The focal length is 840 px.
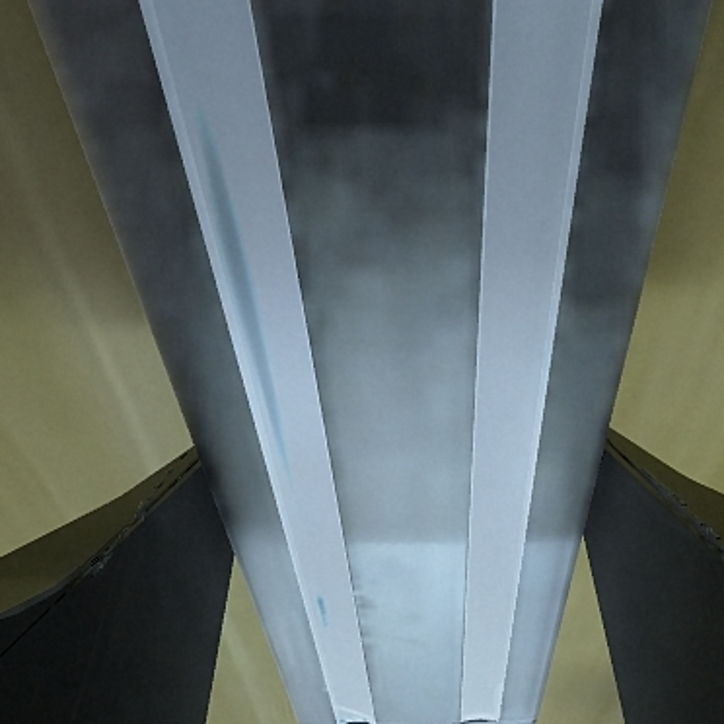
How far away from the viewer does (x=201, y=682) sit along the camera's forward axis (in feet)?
0.410

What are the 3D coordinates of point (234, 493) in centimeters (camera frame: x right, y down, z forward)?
(-1.9, 2.0, 12.9)

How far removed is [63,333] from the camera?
172mm

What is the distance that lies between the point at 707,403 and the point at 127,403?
138mm

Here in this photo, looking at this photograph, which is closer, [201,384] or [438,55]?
[438,55]

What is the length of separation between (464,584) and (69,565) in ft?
0.263

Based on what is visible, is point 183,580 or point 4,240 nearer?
point 183,580

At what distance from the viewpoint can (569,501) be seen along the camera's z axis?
12.9 cm

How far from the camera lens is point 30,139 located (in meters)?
0.138

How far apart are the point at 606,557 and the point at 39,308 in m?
0.115

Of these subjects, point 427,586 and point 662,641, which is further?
point 427,586

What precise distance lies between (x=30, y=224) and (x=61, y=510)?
3.84 inches

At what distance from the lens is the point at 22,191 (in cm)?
14.6

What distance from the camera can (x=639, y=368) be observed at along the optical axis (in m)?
0.191

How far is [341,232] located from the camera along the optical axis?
0.299ft

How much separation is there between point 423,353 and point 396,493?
0.031m

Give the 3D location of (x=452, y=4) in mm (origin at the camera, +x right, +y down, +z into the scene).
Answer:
(8, -30, 73)

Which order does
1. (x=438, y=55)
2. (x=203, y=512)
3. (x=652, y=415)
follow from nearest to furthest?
(x=438, y=55)
(x=203, y=512)
(x=652, y=415)

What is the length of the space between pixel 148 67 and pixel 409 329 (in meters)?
0.041

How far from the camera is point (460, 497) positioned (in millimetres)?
128

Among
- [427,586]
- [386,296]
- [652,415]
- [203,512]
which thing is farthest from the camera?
[652,415]

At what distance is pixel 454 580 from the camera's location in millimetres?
148

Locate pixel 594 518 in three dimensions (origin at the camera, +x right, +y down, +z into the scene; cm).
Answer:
(3.7, 2.5, 13.2)
